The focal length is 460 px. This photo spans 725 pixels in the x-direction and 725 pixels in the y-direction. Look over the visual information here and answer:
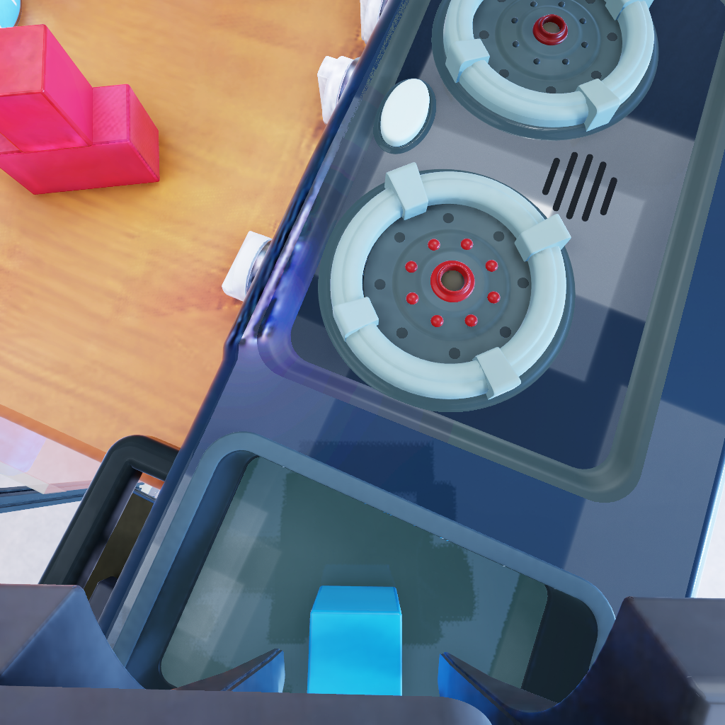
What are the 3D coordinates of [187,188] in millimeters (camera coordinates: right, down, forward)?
(-83, -83, 221)

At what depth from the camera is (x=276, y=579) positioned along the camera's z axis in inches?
6.92

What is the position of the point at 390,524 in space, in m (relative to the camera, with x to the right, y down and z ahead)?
(0.011, 0.063, 0.180)

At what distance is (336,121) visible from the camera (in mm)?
179

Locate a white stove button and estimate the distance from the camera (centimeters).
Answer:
(407, 103), 17.8 centimeters

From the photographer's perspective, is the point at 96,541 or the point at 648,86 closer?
the point at 96,541

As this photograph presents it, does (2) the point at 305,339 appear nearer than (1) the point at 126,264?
Yes

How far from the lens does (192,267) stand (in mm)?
213

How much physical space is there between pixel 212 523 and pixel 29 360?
0.380ft

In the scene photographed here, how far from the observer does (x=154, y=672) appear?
16.6 cm

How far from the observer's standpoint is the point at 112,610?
0.478 ft

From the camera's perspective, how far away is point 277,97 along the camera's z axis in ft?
0.757

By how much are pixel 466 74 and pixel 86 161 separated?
6.46 inches

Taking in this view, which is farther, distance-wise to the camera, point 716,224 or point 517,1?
point 517,1

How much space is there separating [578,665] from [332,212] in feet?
0.565

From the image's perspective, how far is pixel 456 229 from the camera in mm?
170

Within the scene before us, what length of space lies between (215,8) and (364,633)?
0.297 metres

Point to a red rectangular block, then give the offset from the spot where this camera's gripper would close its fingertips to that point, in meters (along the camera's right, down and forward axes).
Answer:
(136, 143), offset (-0.097, -0.186, 0.059)

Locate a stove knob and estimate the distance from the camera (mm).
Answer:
(330, 66), 197 mm

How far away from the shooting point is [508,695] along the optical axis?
0.090 m
